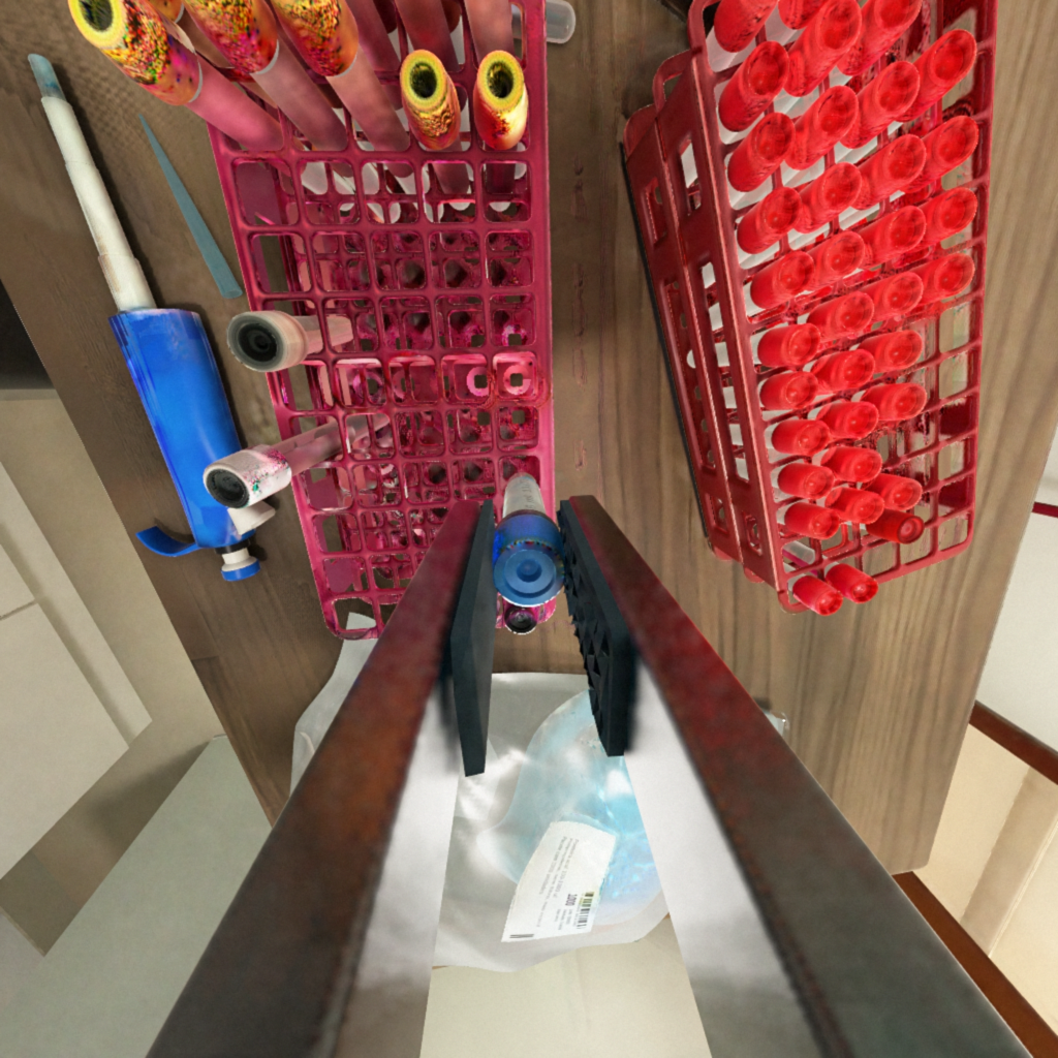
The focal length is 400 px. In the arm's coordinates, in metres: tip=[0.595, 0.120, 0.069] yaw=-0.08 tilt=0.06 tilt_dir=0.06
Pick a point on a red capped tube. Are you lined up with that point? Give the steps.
Red capped tube: pixel (741, 95)
Going straight down, the gripper lands at: (518, 508)
Error right in the picture ≈ 0.079 m
Error up in the picture ≈ 0.115 m
Picture right, in the arm's axes = (cos(yaw), sin(yaw)) = (cos(-0.08), sin(-0.08)) = (0.997, -0.080)
Picture up, in the arm's axes = (-sin(yaw), cos(yaw)) = (0.080, 0.997)
Move = error right * picture right + error up * picture up = 0.079 * (0.997, -0.080) + 0.115 * (0.080, 0.997) = (0.088, 0.108) m
New position = tip + move = (0.595, 0.120) + (0.088, 0.108) = (0.683, 0.228) m
Length of the move = sqrt(0.088^2 + 0.108^2) = 0.139 m
Lined up (within 0.02 m)? 0.139 >= 0.02, so no
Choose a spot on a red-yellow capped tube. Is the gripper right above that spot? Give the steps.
Red-yellow capped tube: pixel (159, 64)
Going straight down, the gripper lands at: (518, 508)
Error right in the picture ≈ -0.078 m
Error up in the picture ≈ 0.110 m
Picture right, in the arm's axes = (cos(yaw), sin(yaw)) = (cos(-0.08), sin(-0.08)) = (0.997, -0.080)
Picture up, in the arm's axes = (-sin(yaw), cos(yaw)) = (0.080, 0.997)
Move = error right * picture right + error up * picture up = -0.078 * (0.997, -0.080) + 0.110 * (0.080, 0.997) = (-0.069, 0.116) m
New position = tip + move = (0.595, 0.120) + (-0.069, 0.116) = (0.526, 0.236) m
Length of the move = sqrt((-0.069)^2 + 0.116^2) = 0.135 m
Lined up (within 0.02 m)? 0.135 >= 0.02, so no
